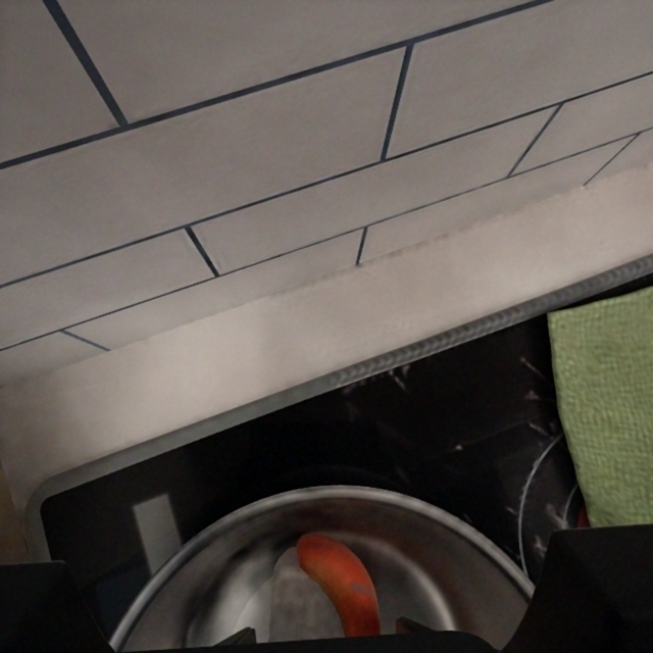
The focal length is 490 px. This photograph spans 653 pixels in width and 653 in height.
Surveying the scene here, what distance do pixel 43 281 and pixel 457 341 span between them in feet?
0.437

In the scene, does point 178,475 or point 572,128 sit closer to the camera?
point 572,128

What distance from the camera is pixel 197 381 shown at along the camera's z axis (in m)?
0.180

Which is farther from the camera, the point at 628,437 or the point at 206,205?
the point at 628,437

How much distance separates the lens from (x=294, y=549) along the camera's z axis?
0.154m

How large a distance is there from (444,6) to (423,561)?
0.504ft

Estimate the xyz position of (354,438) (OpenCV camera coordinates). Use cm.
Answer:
(1.0, 3.9, 17.3)

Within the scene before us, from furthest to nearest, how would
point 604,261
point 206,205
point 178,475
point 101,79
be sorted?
point 604,261
point 178,475
point 206,205
point 101,79

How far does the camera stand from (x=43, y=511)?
0.166m

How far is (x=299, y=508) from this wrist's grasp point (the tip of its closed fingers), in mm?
36

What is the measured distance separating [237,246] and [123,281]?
0.031m

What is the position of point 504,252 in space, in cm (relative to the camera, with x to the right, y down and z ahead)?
(7.0, -2.9, 19.4)

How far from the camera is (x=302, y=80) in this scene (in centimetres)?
8.3

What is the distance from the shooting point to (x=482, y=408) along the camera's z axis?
17.6 centimetres

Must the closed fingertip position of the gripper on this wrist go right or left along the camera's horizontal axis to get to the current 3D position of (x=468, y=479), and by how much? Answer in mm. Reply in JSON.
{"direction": "right", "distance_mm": 49}

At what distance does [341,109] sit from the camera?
9.5 centimetres

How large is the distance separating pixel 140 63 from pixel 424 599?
167mm

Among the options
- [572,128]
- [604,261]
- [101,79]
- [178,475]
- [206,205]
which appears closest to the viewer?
[101,79]

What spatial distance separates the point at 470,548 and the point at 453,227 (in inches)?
4.57

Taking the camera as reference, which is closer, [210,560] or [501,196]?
[210,560]

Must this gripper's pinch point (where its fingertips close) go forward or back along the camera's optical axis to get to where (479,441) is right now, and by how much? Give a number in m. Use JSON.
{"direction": "forward", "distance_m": 0.031}

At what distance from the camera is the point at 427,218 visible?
0.171m

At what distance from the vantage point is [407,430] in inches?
6.85

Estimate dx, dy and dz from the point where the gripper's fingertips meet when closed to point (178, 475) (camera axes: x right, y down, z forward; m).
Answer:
(-0.051, -0.039, 0.026)

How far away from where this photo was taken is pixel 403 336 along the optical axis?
0.609ft

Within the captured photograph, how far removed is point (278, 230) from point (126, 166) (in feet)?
0.174

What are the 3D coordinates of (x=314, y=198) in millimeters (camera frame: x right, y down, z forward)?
(-3, -33, 126)
